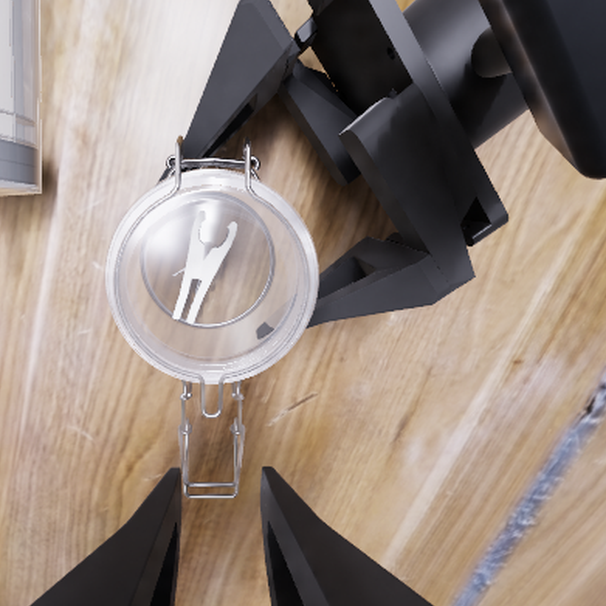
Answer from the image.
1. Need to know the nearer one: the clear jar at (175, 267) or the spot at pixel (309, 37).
clear jar at (175, 267)
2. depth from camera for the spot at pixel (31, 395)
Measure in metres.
0.195
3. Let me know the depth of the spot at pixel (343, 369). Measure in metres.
0.247
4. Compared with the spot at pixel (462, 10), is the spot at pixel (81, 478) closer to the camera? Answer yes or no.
No.
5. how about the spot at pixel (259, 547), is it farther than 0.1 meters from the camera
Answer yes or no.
Yes.
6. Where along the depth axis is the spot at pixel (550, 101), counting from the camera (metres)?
0.080
